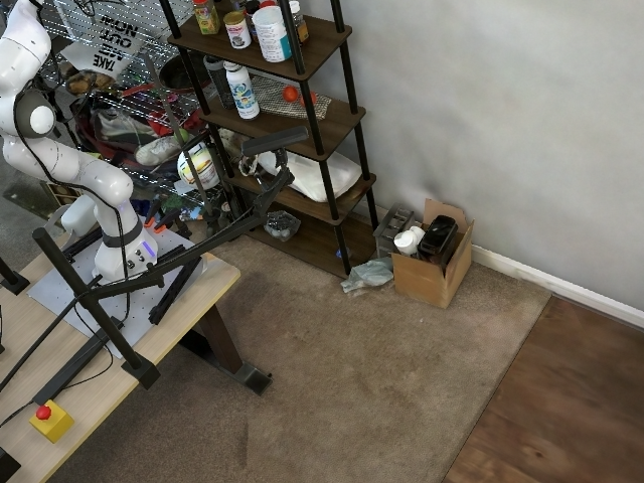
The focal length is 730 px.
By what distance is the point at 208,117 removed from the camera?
2792mm

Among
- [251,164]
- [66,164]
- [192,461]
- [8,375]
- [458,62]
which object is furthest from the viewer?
[251,164]

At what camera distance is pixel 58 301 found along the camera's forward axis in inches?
91.55

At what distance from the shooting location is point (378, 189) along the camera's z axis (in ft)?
10.29

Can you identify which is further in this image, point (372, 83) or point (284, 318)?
point (284, 318)

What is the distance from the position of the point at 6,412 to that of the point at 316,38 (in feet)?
4.86

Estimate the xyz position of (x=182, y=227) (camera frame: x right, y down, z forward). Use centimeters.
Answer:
(-47.8, -4.7, 251.1)

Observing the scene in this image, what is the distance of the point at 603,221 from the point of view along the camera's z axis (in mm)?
2490

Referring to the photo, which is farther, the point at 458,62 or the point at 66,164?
the point at 458,62

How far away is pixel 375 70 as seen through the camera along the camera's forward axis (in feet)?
8.63

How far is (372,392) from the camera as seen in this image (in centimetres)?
273.4

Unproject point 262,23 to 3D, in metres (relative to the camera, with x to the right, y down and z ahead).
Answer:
(-0.184, -0.670, 2.253)

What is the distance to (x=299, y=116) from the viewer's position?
2687mm

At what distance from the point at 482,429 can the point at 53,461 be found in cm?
143.4

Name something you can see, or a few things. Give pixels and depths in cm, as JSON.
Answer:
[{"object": "pale plastic bag", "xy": [369, 270], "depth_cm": 302.5}, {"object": "cardboard box", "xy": [428, 280], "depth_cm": 284.1}, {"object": "shoe", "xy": [156, 157], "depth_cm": 334.5}]

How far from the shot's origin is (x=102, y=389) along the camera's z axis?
6.856ft

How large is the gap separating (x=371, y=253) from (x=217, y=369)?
0.82m

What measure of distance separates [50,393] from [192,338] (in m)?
0.89
